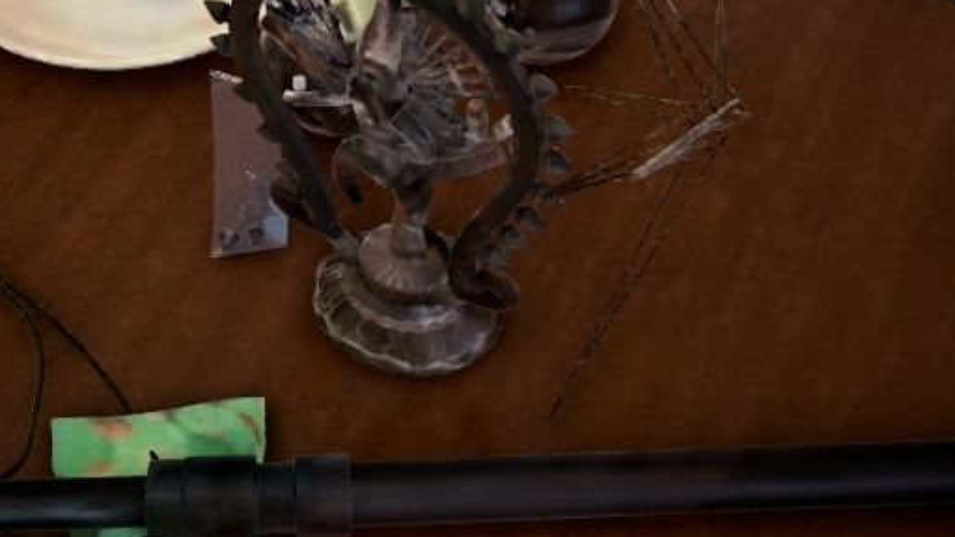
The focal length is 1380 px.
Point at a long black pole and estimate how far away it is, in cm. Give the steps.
Position in the image: (773, 476)
Opposite edges: (334, 453), (336, 536)
Size in the image = √((336 - 334)² + (536 - 453)²) = 83 px
Physical size ≈ 3.0 cm
Distance = focal length × physical size / size in the image = 1380 × 3.0 / 83 = 49.9 cm
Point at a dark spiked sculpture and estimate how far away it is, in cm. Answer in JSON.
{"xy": [405, 327], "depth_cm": 57.8}
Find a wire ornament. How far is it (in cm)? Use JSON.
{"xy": [573, 185], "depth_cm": 47.7}
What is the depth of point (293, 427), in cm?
57.7
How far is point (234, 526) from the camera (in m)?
0.507
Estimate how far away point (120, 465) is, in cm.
56.6
